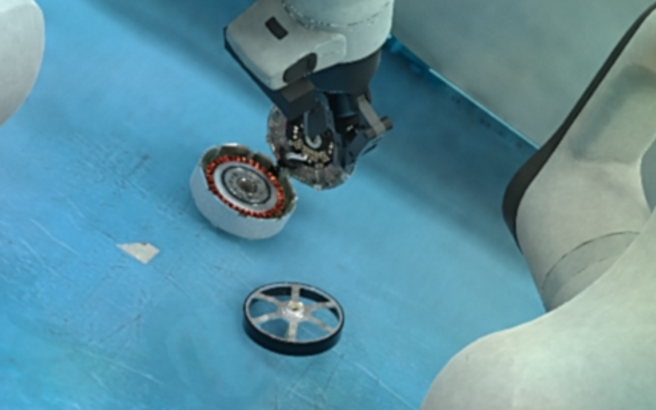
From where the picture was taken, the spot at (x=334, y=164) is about one hundred fifty-three centimetres away.
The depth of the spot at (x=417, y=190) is one hundred seventy-six centimetres.
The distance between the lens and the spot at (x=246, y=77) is one hundred seventy-seven centimetres.
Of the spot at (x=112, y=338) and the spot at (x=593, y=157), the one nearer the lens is the spot at (x=593, y=157).
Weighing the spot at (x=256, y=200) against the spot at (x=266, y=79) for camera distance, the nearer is the spot at (x=266, y=79).
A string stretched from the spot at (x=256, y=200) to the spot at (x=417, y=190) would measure twenty-three centimetres.
